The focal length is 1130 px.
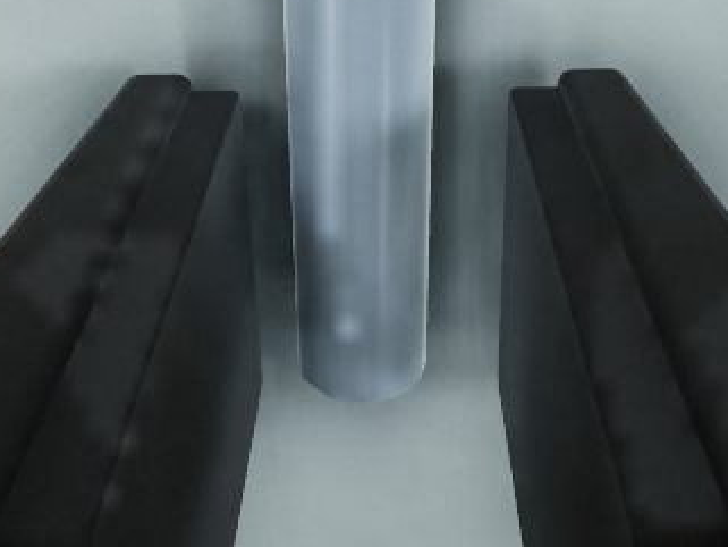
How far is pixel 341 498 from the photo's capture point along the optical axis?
0.293 feet

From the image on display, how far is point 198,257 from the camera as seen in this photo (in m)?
0.055

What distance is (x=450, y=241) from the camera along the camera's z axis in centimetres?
8.0

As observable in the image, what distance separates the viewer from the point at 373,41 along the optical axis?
0.210 ft

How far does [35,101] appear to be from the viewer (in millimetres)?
76

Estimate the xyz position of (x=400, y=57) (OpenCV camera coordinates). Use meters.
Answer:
(0.002, -0.013, 0.065)

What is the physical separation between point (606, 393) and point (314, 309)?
35 millimetres

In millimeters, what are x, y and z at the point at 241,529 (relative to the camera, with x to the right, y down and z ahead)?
(-10, 20, 91)

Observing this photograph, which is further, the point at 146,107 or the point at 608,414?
the point at 146,107

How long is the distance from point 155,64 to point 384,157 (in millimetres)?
18

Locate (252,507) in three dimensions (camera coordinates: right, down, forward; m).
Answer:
(-0.009, 0.018, 0.090)

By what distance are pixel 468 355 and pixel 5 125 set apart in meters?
0.036

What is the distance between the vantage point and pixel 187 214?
5.4 centimetres

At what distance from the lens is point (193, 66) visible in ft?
0.245

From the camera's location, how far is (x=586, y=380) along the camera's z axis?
43 mm

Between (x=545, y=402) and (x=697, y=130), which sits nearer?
(x=545, y=402)

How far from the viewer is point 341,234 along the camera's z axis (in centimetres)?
7.0

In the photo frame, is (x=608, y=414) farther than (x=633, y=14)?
No

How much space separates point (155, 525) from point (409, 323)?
0.032 metres

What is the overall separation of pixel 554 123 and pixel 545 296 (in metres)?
0.014
